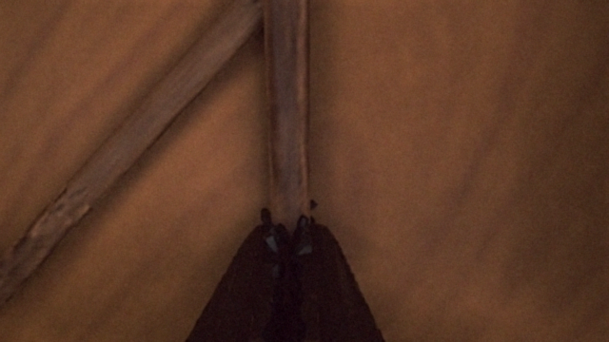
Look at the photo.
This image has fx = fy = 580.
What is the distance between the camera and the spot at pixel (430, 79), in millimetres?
84 mm
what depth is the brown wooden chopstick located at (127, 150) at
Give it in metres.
0.082 m
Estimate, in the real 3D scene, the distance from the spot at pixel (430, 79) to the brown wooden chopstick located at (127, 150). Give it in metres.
0.045 m
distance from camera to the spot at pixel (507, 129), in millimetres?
87 mm
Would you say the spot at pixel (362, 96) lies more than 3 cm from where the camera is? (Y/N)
Y
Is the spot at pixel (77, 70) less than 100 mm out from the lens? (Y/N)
Y
